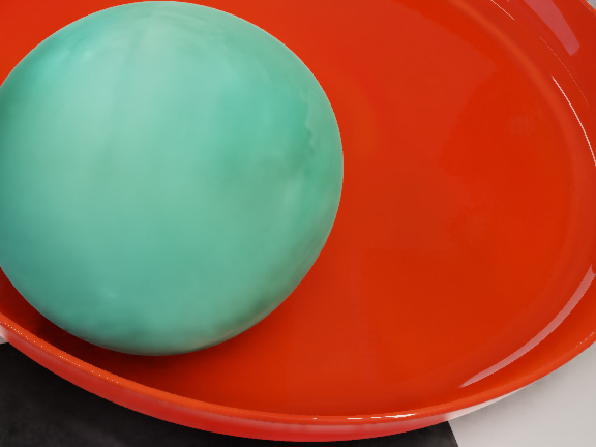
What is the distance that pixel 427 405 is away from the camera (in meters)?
0.17

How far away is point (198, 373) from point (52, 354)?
0.109ft

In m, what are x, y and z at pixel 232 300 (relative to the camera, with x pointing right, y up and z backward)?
(-0.011, -0.013, -0.143)

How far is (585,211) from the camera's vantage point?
0.21m

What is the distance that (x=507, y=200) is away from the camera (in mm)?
212

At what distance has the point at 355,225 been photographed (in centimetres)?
19.9

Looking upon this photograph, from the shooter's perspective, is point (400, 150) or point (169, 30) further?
point (400, 150)

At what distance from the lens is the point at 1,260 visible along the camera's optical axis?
0.14m

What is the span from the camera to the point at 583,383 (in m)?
0.19

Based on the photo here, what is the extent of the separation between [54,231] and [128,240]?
12mm

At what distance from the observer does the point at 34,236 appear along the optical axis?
13.4 centimetres

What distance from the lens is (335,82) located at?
0.746ft

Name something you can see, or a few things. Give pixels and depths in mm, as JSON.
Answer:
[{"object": "green egg shaped toy", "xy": [150, 126], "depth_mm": 129}]

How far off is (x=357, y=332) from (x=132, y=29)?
0.08 m

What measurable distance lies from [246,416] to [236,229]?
1.27 inches

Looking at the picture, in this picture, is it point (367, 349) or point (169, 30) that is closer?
point (169, 30)

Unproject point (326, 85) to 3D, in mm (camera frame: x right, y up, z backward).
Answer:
(7, 35, -226)

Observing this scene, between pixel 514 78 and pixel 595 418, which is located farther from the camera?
pixel 514 78
